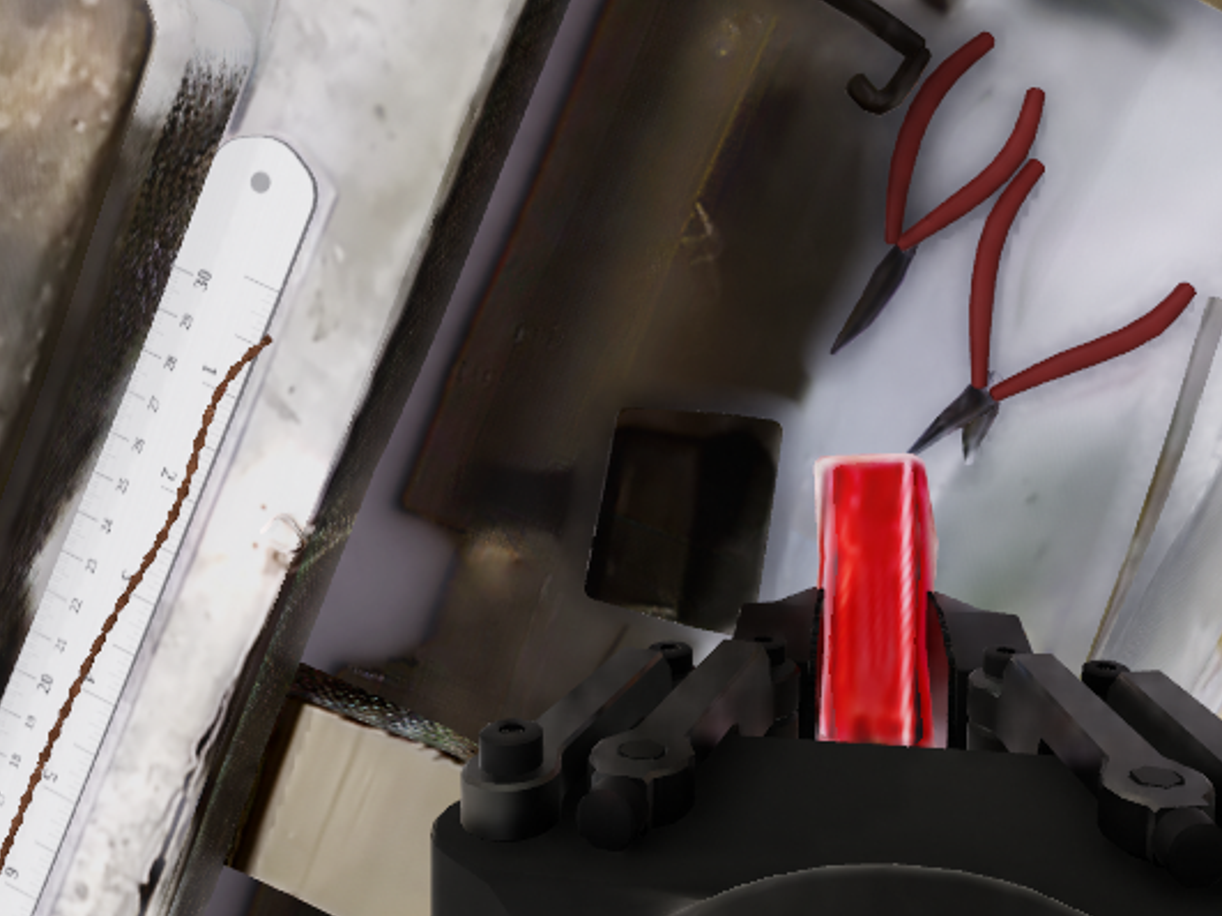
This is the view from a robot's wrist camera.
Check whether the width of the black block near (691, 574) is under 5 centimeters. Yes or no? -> No.
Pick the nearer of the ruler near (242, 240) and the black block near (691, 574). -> The ruler.
